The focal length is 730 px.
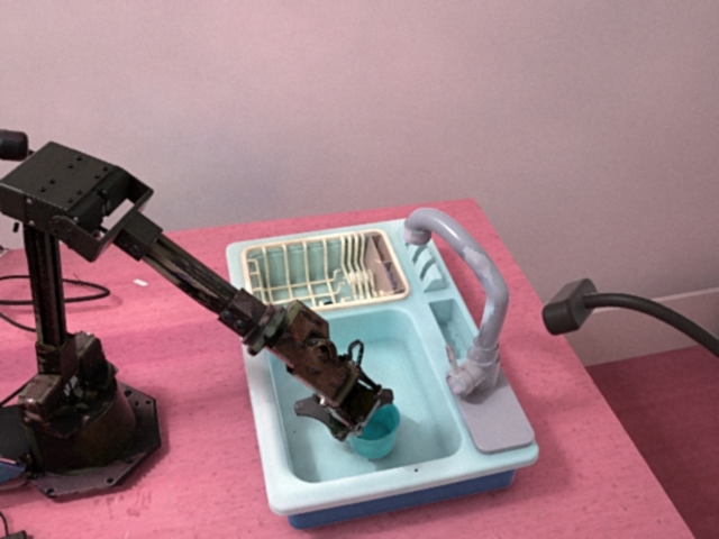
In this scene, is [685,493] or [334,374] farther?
[685,493]

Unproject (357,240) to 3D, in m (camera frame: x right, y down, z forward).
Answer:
(-0.002, -0.039, 0.996)

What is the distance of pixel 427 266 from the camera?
94.3 centimetres

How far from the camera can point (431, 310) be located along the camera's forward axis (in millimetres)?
919

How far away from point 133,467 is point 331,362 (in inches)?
12.60

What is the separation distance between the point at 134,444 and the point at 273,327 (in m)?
0.326

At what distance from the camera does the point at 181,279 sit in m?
0.603

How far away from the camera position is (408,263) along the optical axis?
0.966m

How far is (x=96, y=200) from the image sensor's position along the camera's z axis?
0.573 m

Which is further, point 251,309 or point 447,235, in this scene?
point 447,235

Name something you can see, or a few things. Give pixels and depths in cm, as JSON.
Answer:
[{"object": "blue slab", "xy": [6, 473], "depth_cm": 74.1}, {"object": "rack", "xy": [373, 270], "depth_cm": 98.5}]

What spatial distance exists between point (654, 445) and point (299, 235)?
3.859 ft

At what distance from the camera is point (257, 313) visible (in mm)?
606

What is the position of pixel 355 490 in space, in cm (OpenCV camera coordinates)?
(-0.4, 21.3, 70.6)

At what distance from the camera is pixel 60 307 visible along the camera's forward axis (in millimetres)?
699

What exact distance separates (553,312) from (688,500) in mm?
1317

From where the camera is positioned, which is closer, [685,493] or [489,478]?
[489,478]

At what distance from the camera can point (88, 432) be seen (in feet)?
2.512
